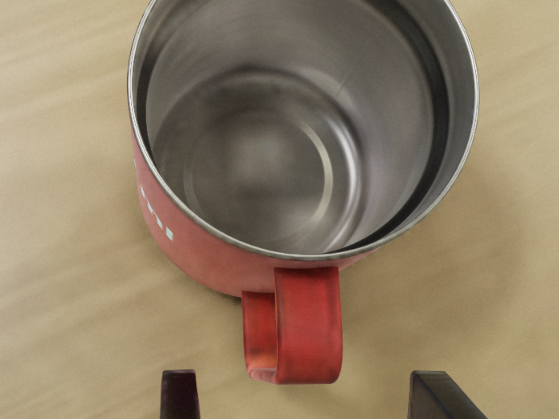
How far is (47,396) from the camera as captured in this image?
0.249 meters

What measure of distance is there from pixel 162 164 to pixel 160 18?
76 millimetres

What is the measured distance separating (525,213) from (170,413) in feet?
0.623

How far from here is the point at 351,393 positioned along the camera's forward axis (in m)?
0.266

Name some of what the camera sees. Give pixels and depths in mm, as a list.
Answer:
- red mug (238, 136): 268 mm

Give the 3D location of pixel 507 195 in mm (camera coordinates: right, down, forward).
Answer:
(83, -5, 290)

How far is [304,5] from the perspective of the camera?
0.741 ft

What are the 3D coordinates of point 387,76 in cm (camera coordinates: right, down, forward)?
(3.1, -3.9, 23.2)

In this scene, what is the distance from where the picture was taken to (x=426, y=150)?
0.690 feet

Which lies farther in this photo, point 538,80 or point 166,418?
point 538,80

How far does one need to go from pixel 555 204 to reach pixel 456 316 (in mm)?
57

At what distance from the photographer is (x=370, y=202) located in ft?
0.852

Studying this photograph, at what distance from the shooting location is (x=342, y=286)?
0.273m

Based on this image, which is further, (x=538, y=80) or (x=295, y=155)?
(x=538, y=80)

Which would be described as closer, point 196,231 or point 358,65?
point 196,231

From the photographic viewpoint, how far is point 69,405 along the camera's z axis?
24.9 centimetres

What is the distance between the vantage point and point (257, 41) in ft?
0.813

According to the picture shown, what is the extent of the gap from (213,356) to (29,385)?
64mm
